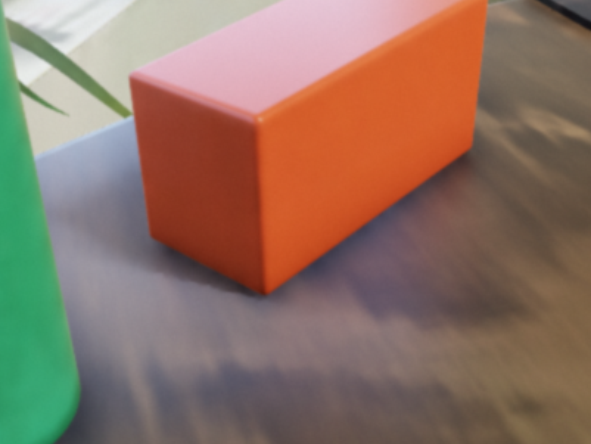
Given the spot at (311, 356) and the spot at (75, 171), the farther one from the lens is the spot at (75, 171).
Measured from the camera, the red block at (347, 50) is 146 millimeters away.
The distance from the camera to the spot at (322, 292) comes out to 147 millimeters.
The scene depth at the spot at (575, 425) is 123 millimeters.
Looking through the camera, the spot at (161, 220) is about 154 millimeters away.
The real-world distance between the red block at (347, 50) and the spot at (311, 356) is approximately 48 millimeters.
